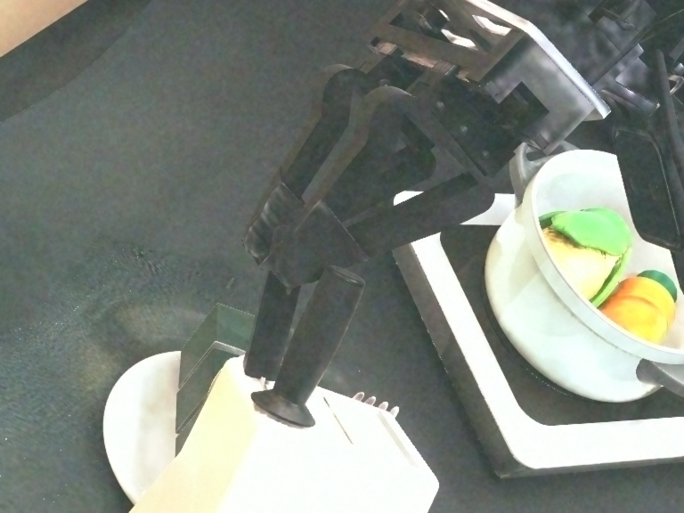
Distance (point (124,1), the black handled utensil near (332,295)): 0.36 m
the black handled utensil near (332,295) camera range: 0.65 m
distance from point (220,187) to point (314,26): 0.15 m
point (362,414) → point (499,240) length: 0.21 m
